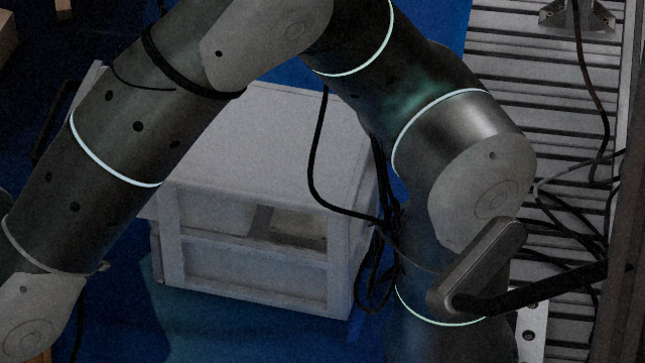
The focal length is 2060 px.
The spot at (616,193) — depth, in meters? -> It's roughly 2.51 m from the lens.
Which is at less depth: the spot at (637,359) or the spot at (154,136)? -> The spot at (154,136) is closest.
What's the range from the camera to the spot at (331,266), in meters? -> Its depth is about 2.33 m.
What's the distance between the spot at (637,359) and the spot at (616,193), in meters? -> Looks like 0.60 m.
